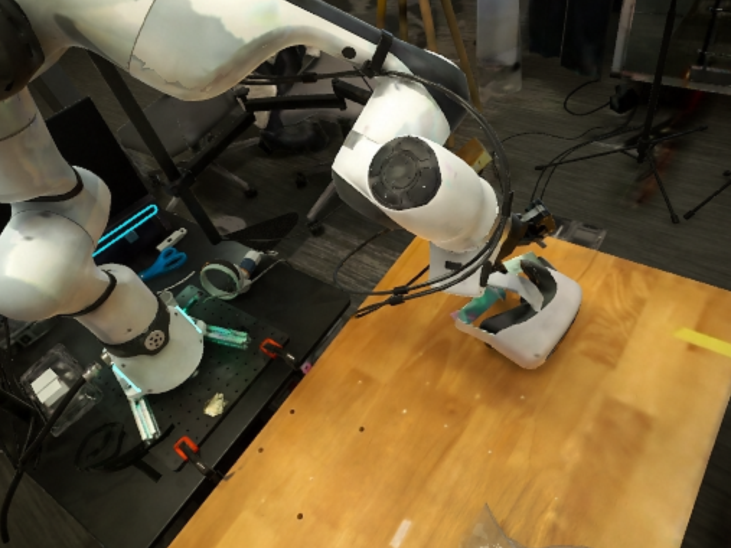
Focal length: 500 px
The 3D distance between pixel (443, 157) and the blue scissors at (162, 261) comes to 94 centimetres.
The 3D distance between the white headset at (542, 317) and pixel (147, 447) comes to 70 centimetres.
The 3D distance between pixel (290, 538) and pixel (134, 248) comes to 81 centimetres.
